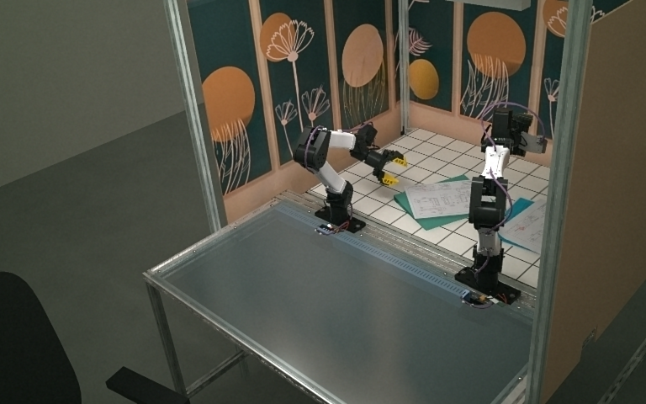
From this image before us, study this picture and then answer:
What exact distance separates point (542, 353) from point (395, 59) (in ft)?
5.492

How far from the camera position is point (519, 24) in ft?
7.940

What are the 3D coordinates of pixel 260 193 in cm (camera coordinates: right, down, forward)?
(-23.9, -3.4, 249.7)

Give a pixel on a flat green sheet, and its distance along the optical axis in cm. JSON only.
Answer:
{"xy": [424, 223], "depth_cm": 230.3}

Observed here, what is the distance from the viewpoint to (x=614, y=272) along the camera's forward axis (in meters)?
1.773

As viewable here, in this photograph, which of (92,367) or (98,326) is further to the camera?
(98,326)

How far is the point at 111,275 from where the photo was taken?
3.496 metres

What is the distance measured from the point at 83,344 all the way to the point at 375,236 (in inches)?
63.06

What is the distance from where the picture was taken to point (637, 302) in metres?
2.982

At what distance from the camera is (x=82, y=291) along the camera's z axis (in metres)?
3.396

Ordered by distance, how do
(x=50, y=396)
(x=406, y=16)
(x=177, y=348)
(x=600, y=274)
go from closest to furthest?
(x=600, y=274) → (x=50, y=396) → (x=406, y=16) → (x=177, y=348)

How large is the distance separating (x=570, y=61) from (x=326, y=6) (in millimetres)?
1440

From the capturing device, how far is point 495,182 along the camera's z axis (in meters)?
1.677

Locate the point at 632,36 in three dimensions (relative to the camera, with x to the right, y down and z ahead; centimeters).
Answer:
(62.5, -33.3, 132.1)

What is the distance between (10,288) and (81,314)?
1.614 m

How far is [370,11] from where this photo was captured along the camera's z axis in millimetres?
2632

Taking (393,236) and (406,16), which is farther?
(406,16)

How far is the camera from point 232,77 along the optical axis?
2.224 m
